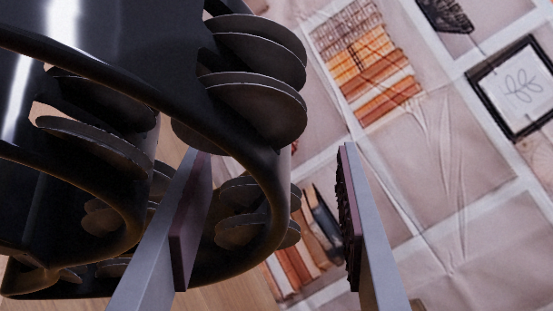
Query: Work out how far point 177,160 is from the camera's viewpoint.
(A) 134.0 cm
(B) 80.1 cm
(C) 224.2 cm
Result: (B)
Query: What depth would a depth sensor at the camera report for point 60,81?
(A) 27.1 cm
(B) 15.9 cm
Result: (B)
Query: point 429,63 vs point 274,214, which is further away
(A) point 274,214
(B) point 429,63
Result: (B)
